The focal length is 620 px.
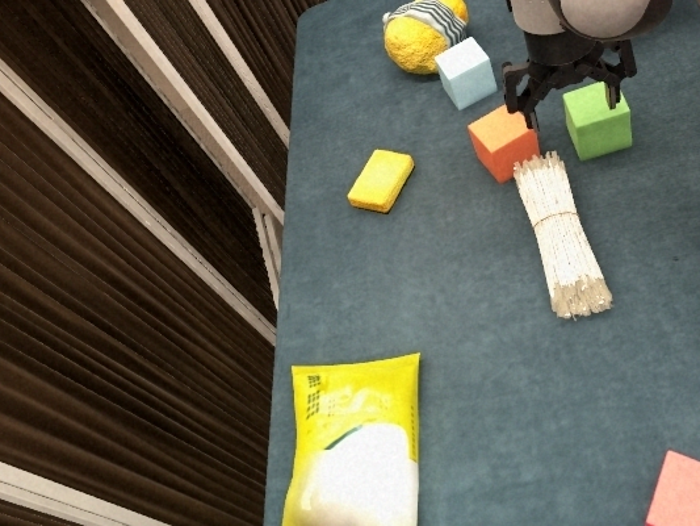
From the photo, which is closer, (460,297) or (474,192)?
(460,297)

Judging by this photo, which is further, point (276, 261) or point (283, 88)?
point (276, 261)

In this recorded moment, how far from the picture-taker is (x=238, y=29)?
1.47 meters

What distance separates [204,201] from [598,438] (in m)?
1.17

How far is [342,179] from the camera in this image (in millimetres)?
1036

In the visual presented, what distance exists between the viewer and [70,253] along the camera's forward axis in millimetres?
1013

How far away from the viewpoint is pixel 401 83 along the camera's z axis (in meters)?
1.11

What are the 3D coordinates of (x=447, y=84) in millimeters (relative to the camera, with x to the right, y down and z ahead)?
(159, -291, 1008)

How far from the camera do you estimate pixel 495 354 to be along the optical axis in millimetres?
759

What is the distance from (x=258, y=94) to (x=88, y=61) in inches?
15.62

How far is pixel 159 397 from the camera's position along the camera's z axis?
3.729ft

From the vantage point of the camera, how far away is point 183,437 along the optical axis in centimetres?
118.9

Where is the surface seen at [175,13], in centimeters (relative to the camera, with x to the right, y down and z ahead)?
(-31.1, -44.4, 111.0)

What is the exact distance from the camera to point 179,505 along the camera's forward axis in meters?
1.12

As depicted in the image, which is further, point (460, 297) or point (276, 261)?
point (276, 261)

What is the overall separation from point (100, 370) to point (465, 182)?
65.7cm

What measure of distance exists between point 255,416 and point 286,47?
0.93m
